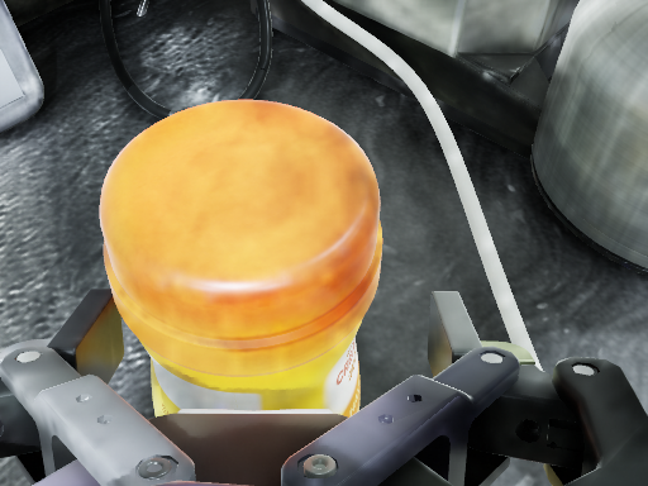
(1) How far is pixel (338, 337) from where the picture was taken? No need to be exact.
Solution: Approx. 18 cm
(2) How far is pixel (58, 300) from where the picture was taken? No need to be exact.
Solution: Approx. 36 cm
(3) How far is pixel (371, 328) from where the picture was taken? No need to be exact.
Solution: Approx. 36 cm
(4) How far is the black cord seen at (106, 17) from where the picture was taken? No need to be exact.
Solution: Approx. 51 cm
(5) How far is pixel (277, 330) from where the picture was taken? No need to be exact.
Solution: Approx. 17 cm
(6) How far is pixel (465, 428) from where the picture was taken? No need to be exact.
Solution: Approx. 14 cm
